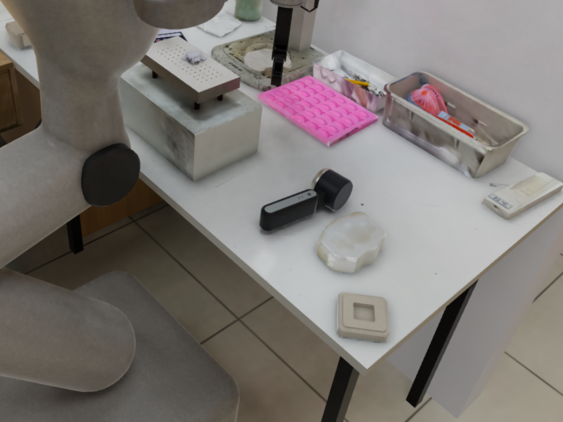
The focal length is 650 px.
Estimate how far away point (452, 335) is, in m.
1.52
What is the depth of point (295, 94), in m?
1.33
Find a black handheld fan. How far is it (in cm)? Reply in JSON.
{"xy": [284, 211], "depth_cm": 100.4}
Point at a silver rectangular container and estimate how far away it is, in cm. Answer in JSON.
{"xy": [489, 122], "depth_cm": 124.7}
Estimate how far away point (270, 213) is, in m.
0.99
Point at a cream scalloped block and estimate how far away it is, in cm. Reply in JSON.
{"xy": [354, 241], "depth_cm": 98.0}
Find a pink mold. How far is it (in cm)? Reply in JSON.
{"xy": [342, 114], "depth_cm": 128.9}
